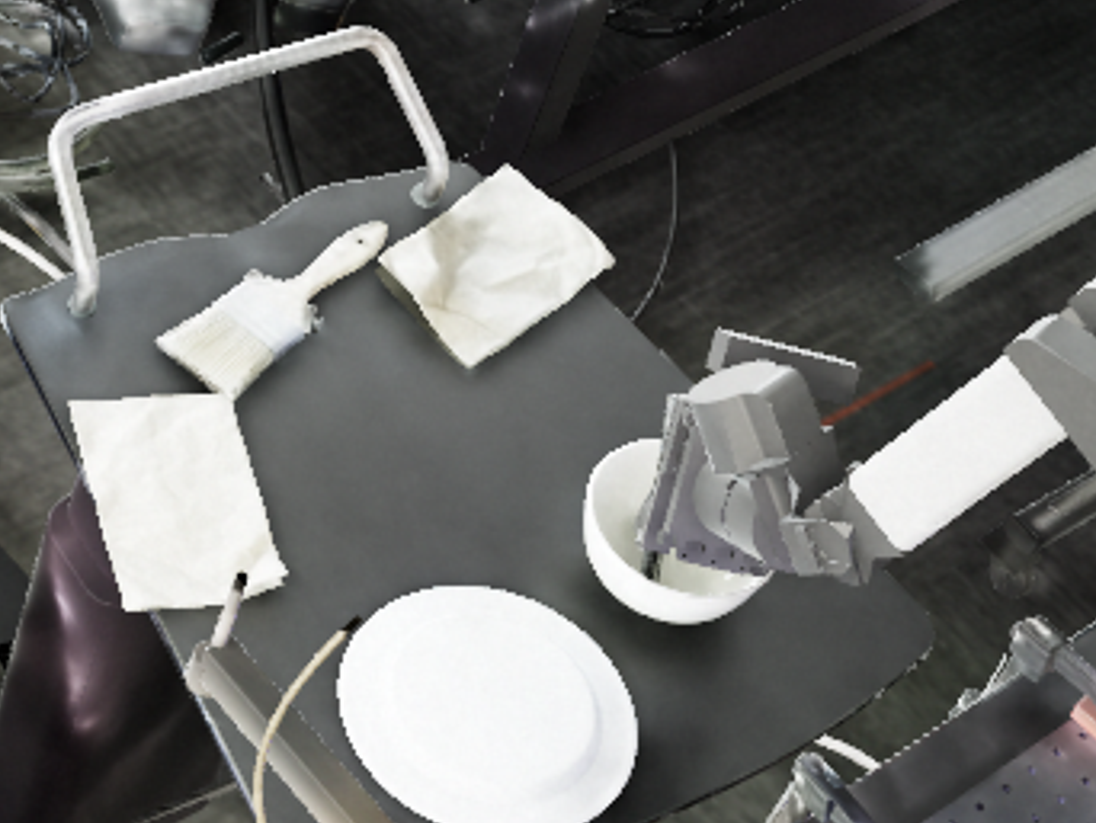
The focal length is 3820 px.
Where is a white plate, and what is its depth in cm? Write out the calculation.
Position in the image: (514, 754)
Opposite edges: (349, 643), (624, 781)
Size in the image = sqrt((624 - 349)^2 + (781 - 643)^2) = 308 px
Actual size: about 19.2 cm
Depth = focal length * actual size / size in the image = 3820 * 19.2 / 308 = 238.1 cm
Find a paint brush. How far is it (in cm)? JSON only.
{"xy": [270, 331], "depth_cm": 253.5}
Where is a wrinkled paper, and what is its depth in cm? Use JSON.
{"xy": [158, 453], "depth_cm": 244.8}
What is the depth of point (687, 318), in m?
3.668
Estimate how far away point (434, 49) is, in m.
3.823
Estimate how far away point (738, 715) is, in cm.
244.3
